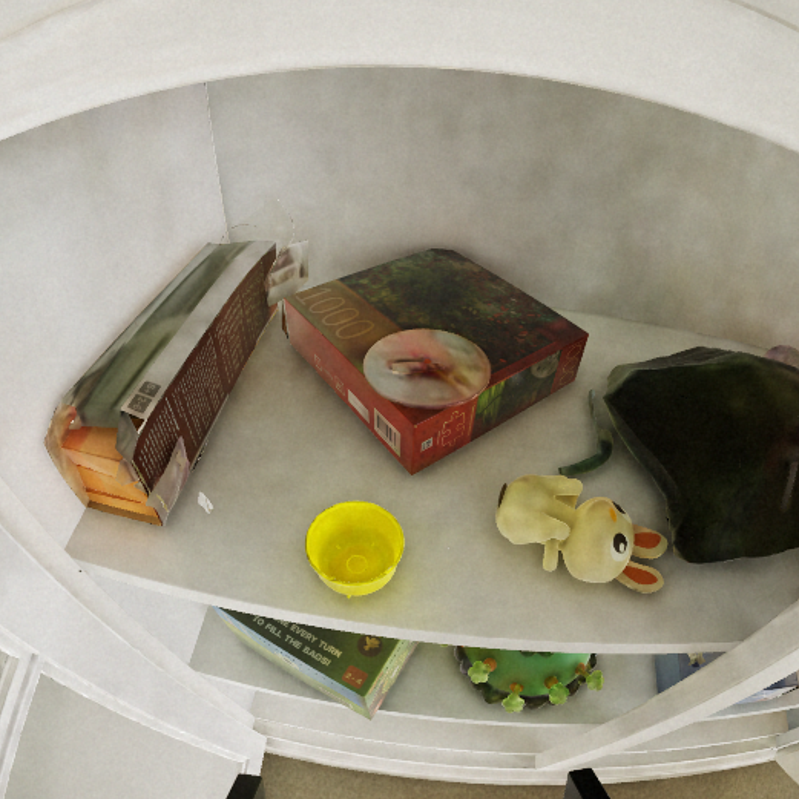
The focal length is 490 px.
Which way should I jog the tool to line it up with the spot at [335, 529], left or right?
left
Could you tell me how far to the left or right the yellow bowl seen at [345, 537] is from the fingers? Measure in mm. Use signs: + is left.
40
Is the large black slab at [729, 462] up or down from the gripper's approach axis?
up
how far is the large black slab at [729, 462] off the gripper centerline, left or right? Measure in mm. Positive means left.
-228
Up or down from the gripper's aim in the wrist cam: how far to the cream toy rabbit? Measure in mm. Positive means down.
-43
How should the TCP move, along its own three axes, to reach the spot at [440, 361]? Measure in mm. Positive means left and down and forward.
[-28, -174, 238]
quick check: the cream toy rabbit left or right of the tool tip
right
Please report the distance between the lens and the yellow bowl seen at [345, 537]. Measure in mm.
317
